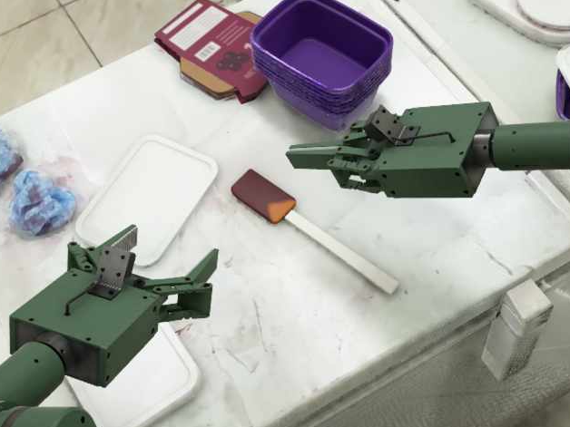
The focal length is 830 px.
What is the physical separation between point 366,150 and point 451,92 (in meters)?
0.345

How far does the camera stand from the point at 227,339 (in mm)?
983

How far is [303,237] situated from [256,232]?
6.1 centimetres

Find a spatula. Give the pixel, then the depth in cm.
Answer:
(274, 204), 106.6 cm

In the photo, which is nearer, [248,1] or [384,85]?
[384,85]

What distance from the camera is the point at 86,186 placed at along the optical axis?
111.6 cm

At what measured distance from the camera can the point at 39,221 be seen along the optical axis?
1063mm

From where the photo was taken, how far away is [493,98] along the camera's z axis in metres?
1.133

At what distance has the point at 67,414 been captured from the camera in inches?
20.56

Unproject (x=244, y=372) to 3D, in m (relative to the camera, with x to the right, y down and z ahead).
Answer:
(-0.047, 0.183, 0.961)

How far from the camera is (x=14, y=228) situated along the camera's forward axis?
3.531ft

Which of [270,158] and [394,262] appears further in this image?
[270,158]

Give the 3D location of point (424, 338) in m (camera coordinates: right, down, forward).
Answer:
(0.163, 0.146, 0.981)

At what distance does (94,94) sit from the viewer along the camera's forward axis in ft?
3.933

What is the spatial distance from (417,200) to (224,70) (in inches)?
13.36

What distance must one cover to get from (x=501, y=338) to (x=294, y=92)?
409 mm

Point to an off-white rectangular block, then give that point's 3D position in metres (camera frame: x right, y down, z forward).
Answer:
(529, 317), at (0.285, 0.122, 0.980)

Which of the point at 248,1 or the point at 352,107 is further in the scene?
the point at 248,1

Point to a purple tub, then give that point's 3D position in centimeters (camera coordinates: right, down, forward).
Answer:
(329, 25), at (6.0, -25.3, 111.8)

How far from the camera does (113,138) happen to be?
3.787 feet
